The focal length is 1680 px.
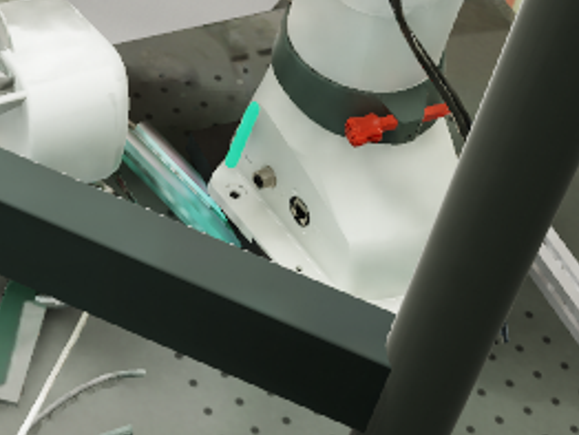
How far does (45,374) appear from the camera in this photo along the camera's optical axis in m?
1.158

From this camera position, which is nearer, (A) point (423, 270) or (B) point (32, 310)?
(A) point (423, 270)

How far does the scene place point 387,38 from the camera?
1.105m

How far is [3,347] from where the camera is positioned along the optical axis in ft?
3.788

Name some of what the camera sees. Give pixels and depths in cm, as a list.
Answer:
- white curved shell (20, 80): 102.4 cm
- green strip (16, 301): 118.1 cm

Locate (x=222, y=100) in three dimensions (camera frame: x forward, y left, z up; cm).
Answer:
(136.6, 5.5, 9.5)

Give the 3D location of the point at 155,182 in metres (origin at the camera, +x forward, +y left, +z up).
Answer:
(1.284, 0.102, 0.027)

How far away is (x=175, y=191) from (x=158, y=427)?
7.73 inches

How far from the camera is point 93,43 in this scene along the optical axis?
41.38 inches

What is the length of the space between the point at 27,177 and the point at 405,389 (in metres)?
0.155

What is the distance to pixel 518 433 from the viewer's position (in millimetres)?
1209

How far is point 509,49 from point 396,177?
68.6 centimetres

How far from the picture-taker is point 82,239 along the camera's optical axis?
596 millimetres

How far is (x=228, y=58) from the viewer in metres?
1.400

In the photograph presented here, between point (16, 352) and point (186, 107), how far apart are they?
0.945 feet

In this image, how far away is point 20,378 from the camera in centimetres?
114.4
